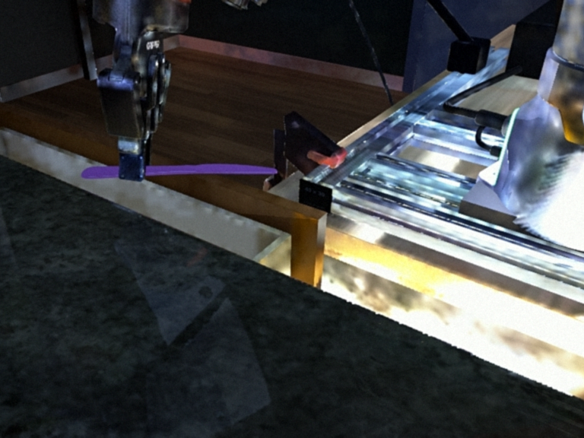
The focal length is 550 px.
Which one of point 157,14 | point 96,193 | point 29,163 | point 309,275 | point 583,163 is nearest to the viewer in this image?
point 157,14

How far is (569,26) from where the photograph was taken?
0.43 m

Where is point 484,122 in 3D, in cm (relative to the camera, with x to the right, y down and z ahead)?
(22.0, -11.0, 64.3)

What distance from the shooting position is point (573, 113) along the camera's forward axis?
0.44 m

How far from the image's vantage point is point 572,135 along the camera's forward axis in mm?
443

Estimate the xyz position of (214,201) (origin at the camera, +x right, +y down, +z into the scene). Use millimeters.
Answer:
(-82, -19, 572)

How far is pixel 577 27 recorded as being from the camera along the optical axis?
1.388 ft

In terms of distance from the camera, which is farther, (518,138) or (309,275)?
(309,275)

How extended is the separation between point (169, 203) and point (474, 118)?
1.196ft

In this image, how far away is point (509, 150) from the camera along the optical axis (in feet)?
1.68

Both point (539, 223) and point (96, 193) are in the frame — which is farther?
point (96, 193)

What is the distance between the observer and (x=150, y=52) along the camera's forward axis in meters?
0.44

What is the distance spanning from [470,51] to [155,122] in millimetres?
593

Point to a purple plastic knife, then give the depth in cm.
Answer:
(199,169), 48.4 cm

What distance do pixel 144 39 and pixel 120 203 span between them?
0.892 ft

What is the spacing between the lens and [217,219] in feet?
1.86

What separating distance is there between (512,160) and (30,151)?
0.58 m

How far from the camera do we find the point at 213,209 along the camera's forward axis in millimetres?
564
